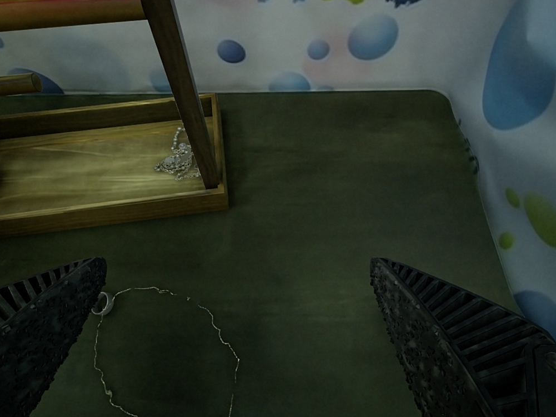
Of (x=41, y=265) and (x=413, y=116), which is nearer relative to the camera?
(x=41, y=265)

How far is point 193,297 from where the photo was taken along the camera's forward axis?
1.165ft

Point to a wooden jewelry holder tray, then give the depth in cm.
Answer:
(33, 156), 43.5 cm

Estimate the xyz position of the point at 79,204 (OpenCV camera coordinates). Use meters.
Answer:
(-0.234, -0.005, 0.402)

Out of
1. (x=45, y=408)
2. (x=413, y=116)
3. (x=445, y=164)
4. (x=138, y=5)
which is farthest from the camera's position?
(x=413, y=116)

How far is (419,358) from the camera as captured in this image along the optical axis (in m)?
0.092

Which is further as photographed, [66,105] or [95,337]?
[66,105]

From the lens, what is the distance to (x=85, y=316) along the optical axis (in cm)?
11.2

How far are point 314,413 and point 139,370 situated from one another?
0.167 metres

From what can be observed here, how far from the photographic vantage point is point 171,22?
0.208 metres

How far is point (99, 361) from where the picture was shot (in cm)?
32.7

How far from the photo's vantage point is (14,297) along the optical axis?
0.312ft

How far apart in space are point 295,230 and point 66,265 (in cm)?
29.4

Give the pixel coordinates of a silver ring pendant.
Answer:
(111,302)

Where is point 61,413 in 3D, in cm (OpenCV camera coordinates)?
(-19.5, 18.5, 30.7)

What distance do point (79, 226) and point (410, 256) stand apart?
1.223 feet

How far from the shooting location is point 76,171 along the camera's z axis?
424 millimetres

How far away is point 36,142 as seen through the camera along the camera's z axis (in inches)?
17.51

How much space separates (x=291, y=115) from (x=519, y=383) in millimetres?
433
